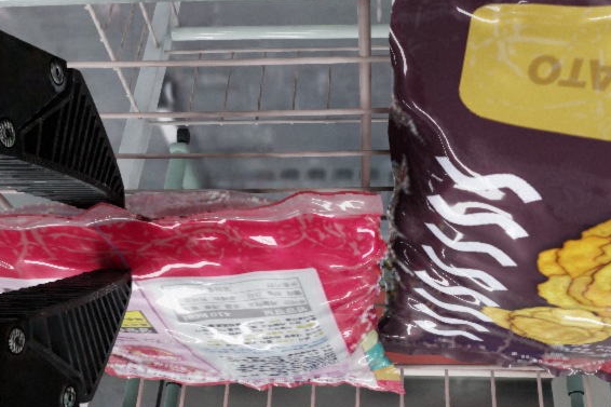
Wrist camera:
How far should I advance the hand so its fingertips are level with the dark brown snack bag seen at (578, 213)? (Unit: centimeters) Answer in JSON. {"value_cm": 1.7}
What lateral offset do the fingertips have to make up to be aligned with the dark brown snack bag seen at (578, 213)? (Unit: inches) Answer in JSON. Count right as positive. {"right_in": 5.7}
